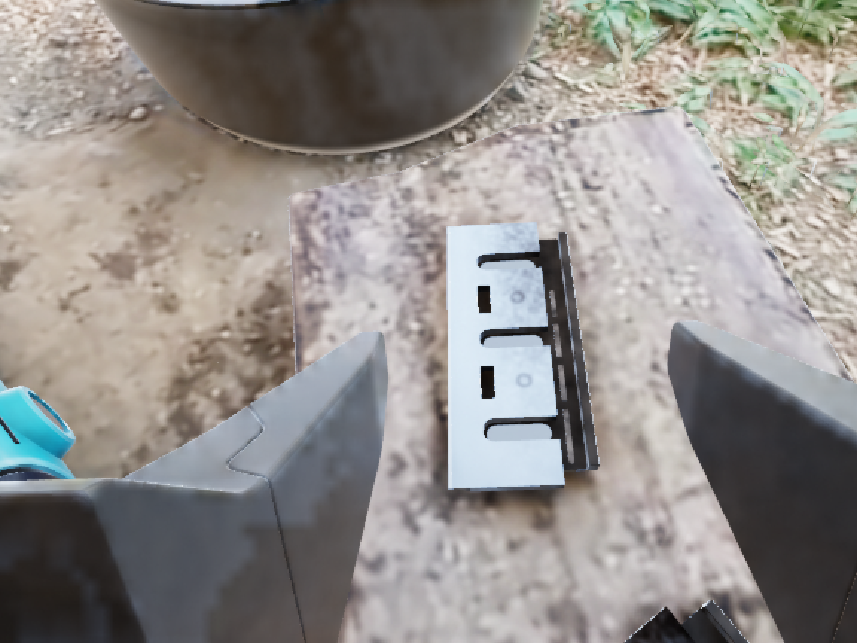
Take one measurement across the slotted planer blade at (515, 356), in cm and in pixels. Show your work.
True size ≈ 3.6 cm
Edge pixels: (448, 356), (584, 356)
Apparent size = 584 − 448 = 136 px
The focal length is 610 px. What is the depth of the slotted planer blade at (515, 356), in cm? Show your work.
Depth = focal length × true size ÷ apparent size = 610 × 3.6 ÷ 136 = 16.1 cm
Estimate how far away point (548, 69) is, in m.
0.329
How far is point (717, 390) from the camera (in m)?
0.091
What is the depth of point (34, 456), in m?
0.172
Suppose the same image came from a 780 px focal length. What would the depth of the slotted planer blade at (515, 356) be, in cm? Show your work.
Depth = focal length × true size ÷ apparent size = 780 × 3.6 ÷ 136 = 20.6 cm
